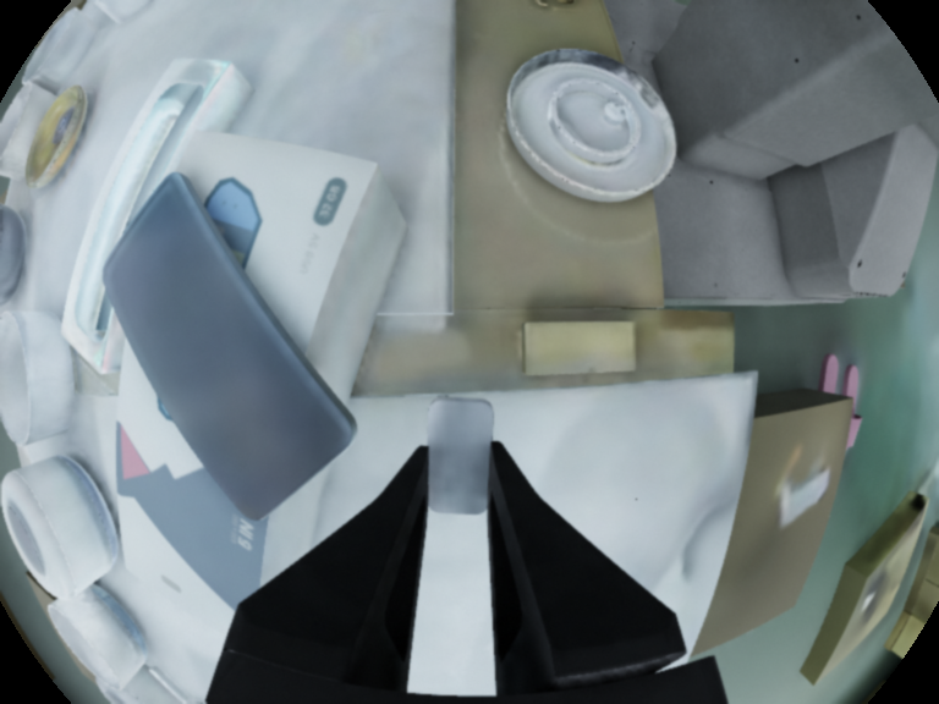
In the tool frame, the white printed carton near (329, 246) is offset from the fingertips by 50mm left, 55mm up and 50mm forward.
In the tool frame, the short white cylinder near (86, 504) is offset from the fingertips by 372mm left, 141mm down and 13mm forward.
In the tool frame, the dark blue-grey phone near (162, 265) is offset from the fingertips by 131mm left, 59mm up and 38mm forward.
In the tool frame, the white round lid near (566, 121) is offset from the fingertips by 73mm right, 121mm up and 198mm forward.
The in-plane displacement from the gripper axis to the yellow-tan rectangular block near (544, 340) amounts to 49mm right and 21mm down.
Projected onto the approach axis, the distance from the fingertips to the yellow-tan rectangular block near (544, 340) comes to 121mm.
